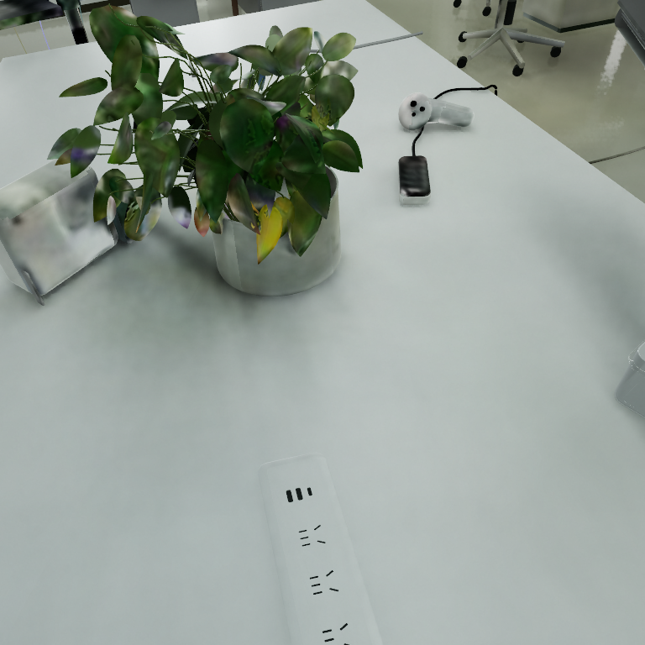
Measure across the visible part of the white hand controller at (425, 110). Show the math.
Real size ≈ 12.9 cm
Opposite edges: (398, 112), (469, 108)
Size in the image = √((469 − 398)² + (112 − 108)²) = 71 px
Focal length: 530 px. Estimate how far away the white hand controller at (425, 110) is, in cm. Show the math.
Distance = focal length × real size / size in the image = 530 × 12.9 / 71 = 96.3 cm
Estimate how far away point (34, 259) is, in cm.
74.0
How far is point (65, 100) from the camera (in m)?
1.374
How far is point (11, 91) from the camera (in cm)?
147.2
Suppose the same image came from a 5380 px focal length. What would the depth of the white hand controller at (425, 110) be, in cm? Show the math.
Distance = focal length × real size / size in the image = 5380 × 12.9 / 71 = 977.5 cm
